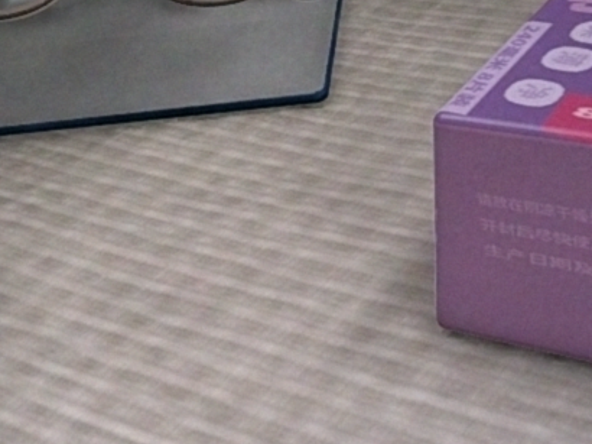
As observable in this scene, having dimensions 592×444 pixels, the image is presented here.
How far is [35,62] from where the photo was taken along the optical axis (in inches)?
15.68

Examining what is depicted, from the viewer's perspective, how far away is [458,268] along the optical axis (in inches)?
9.77

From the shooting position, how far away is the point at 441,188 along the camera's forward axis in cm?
24.2

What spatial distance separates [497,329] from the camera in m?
0.250

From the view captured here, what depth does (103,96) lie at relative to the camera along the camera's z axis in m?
0.369

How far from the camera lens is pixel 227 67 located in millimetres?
373

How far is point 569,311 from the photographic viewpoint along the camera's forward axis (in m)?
0.240

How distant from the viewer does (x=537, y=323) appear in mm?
245

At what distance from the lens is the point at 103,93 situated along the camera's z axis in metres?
0.371
